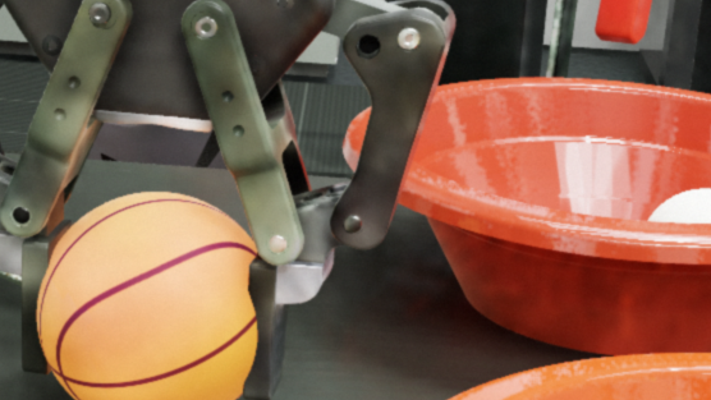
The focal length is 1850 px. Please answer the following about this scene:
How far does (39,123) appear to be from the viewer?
0.45m

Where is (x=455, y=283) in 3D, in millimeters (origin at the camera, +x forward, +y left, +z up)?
(606, -33, -27)

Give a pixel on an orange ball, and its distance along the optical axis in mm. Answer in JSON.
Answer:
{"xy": [180, 335], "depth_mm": 448}

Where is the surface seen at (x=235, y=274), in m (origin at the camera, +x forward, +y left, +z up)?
(0.458, 0.030, -0.018)

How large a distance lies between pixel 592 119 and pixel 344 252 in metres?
0.10

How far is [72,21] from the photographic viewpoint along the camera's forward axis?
445mm

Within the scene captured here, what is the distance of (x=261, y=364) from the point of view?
465 mm

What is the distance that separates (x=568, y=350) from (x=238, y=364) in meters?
0.13

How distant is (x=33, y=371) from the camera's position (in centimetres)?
47.4

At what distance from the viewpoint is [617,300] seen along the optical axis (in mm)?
535

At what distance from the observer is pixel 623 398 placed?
403mm

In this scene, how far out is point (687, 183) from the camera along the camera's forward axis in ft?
2.11

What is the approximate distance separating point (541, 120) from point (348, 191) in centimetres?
21.5

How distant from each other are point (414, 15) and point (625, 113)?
0.770 feet

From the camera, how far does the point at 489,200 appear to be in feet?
1.71
